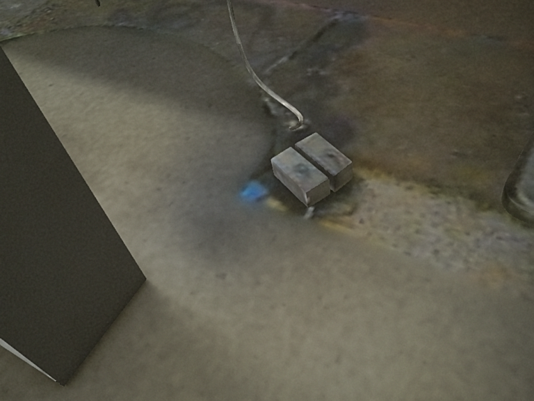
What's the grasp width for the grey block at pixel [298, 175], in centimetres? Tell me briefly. The width across the grey block at pixel [298, 175] works out to 4.4 centimeters.
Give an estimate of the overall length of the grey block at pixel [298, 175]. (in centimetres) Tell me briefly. Measured end to end, the grey block at pixel [298, 175] is approximately 8.2 centimeters.
